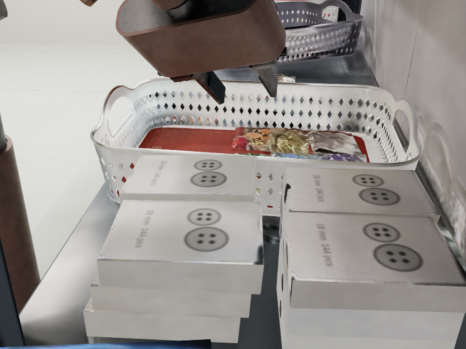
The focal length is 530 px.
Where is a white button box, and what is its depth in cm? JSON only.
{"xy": [349, 263], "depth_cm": 35.2}
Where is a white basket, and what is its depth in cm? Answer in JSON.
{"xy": [385, 155], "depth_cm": 65.6}
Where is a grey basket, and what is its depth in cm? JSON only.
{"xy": [338, 34], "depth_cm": 107.7}
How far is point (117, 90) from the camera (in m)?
0.648
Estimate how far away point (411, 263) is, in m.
0.352
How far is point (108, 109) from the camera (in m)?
0.614
